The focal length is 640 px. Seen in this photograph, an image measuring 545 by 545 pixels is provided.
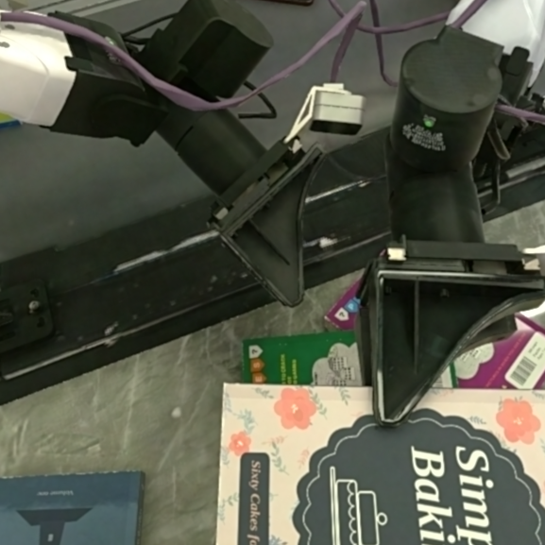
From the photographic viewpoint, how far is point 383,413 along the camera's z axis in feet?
1.102

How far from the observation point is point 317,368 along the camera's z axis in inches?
24.00

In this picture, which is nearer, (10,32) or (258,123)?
(10,32)

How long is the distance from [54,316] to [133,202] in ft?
0.514

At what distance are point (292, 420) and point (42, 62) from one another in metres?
0.270

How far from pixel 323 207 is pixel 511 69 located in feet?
1.098

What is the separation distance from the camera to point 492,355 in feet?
2.025

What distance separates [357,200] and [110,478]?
385mm

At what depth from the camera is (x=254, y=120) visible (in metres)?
0.795

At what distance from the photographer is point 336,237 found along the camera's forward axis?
712mm

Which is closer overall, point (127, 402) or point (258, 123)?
point (127, 402)

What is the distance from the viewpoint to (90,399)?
65.1 cm

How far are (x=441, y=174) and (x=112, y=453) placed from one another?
417mm

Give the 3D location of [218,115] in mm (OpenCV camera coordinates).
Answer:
(-42, -125, 498)

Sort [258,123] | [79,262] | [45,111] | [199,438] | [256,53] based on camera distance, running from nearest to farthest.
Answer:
[45,111] → [256,53] → [199,438] → [79,262] → [258,123]

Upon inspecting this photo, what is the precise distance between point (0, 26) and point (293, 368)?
38.0 centimetres

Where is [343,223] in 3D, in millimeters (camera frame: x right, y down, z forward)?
(81, -57, 720)

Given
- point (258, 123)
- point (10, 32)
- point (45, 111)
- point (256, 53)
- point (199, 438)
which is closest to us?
point (10, 32)

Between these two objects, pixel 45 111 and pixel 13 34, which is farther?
pixel 45 111

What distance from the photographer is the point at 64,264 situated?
71.7 centimetres

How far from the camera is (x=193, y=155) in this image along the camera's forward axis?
500 millimetres

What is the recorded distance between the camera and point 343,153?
2.497 feet

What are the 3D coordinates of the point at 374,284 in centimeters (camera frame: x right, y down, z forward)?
(5.6, 0.6, 35.2)
